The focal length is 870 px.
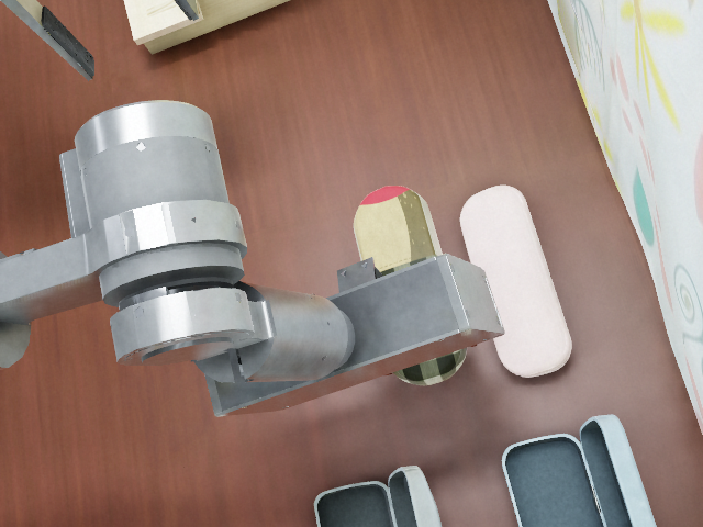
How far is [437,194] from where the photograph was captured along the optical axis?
761mm

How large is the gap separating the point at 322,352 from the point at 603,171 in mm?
397

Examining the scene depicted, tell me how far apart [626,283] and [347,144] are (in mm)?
275

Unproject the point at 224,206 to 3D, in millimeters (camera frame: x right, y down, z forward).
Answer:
(-52, -23, 358)

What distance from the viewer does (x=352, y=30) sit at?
32.79 inches

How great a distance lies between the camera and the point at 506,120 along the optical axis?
77.1 cm

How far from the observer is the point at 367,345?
48.2 cm

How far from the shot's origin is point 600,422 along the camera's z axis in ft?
1.97

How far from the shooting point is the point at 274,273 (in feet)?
2.52

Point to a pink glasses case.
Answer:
[514, 281]

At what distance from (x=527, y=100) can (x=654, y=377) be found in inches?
10.44

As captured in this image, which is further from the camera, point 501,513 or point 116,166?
point 501,513

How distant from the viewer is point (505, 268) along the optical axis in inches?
27.11

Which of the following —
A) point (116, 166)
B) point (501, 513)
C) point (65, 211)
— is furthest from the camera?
point (65, 211)

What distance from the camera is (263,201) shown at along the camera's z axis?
793mm

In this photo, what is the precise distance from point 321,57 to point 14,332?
50.3cm

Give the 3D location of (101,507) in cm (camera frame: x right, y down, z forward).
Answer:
(-21.1, 20.6, 73.0)

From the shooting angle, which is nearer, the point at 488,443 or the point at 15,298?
the point at 15,298
